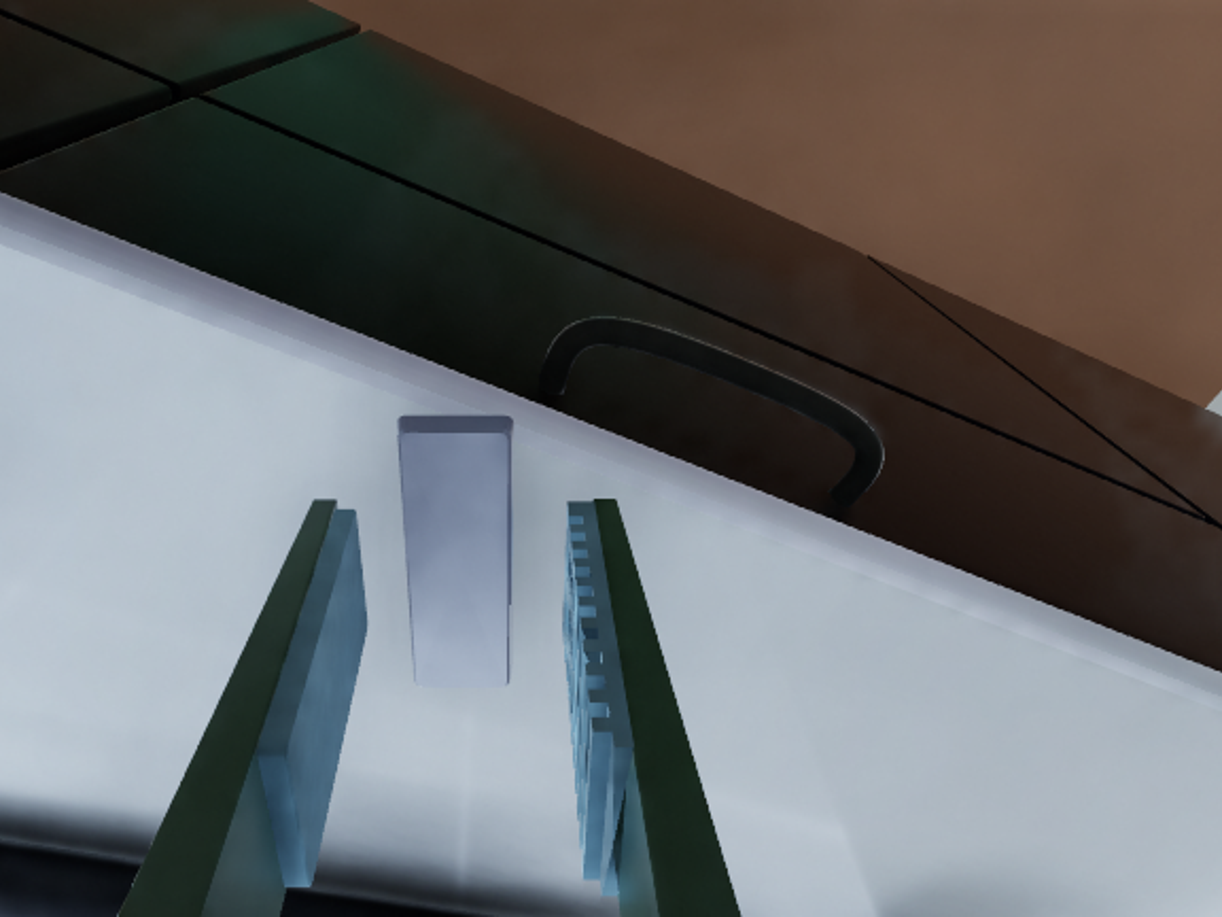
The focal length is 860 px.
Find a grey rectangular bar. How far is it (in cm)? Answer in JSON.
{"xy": [452, 527], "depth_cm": 12.9}
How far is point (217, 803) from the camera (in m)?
0.080
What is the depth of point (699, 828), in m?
0.078
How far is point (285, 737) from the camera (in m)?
0.088
